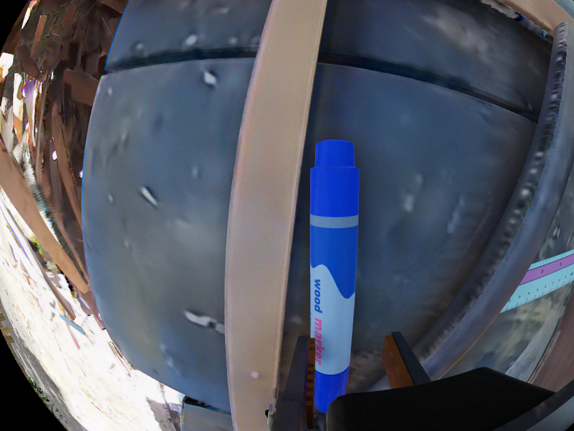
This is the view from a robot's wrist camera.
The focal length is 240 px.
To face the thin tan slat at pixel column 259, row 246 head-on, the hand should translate thirty-seven millimetres to the left and forty-six millimetres up.
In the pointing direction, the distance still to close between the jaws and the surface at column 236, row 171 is nine millimetres.
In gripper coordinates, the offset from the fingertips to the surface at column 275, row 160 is thirty millimetres to the left, eighty millimetres up and ten millimetres forward.
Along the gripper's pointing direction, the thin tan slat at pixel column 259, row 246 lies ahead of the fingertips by nine millimetres.
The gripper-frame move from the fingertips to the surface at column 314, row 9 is fifteen millimetres to the left, one hundred fifty-two millimetres up and ten millimetres forward.
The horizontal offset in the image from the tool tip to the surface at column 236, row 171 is forty-seven millimetres to the left.
